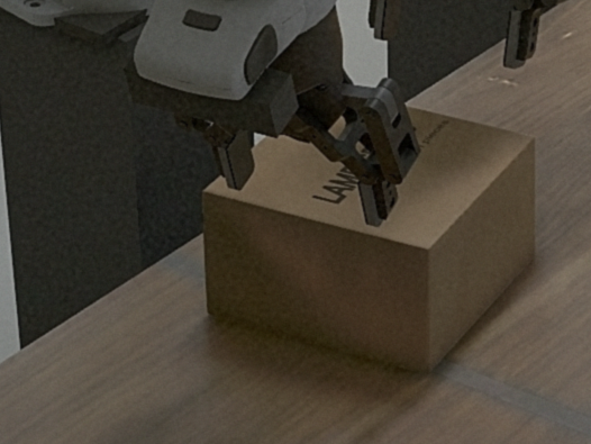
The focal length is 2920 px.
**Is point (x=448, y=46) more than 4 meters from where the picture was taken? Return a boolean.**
false

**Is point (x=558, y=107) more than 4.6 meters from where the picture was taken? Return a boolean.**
false

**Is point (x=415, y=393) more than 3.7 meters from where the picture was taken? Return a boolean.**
false

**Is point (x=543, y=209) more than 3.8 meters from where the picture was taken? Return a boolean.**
false

